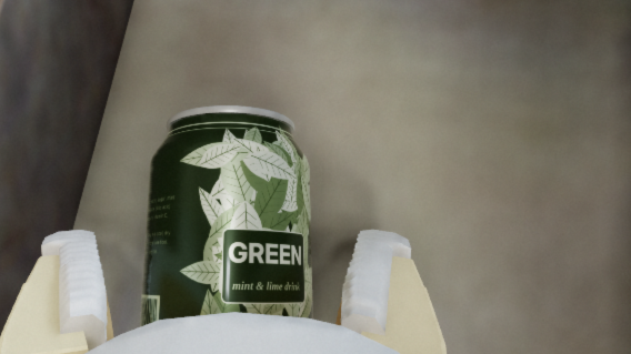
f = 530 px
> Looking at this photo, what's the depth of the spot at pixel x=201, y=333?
7.8 cm
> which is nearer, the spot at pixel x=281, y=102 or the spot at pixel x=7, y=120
The spot at pixel x=7, y=120
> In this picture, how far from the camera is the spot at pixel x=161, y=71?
26.1 cm
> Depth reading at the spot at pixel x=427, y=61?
26.4 cm
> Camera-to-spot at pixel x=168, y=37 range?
26.5 cm
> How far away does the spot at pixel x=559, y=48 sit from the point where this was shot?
26.7 cm
